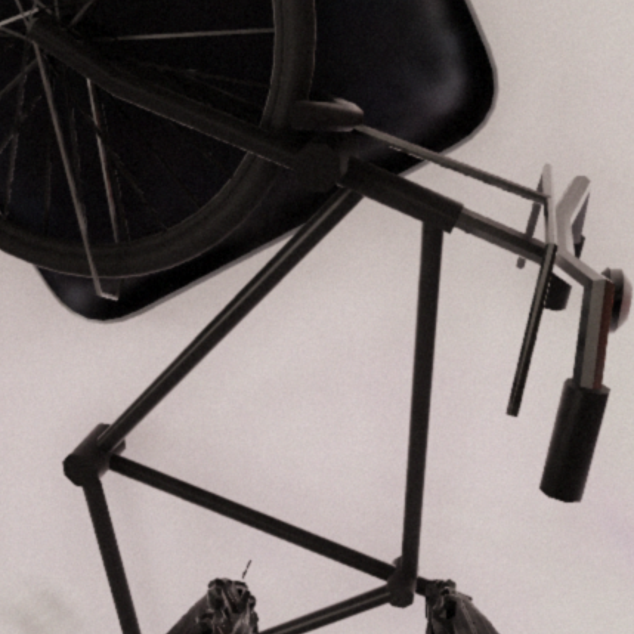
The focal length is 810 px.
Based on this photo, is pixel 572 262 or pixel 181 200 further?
pixel 181 200

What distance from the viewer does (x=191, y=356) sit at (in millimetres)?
121

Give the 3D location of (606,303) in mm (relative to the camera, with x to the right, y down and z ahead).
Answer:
(29, -1, 82)

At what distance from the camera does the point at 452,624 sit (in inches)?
3.24

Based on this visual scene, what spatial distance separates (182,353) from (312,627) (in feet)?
0.17

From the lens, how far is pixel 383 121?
0.12 metres

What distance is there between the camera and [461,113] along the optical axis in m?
0.12

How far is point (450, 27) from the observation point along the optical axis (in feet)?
0.39

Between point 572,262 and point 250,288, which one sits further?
point 250,288

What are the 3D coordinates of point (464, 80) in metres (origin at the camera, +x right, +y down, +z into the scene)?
(0.021, -0.034, 0.120)

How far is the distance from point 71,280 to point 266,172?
3.9 cm

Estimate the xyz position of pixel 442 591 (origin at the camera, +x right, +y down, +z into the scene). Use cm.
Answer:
(1.3, 2.9, 8.5)

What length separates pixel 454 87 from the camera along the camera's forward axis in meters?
0.12

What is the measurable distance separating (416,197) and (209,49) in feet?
0.13

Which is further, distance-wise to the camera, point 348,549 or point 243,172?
point 348,549

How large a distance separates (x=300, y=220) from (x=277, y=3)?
0.03 meters

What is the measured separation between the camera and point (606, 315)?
8.2cm

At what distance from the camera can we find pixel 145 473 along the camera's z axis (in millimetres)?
134

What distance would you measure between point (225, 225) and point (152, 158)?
19mm

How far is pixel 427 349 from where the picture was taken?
112mm
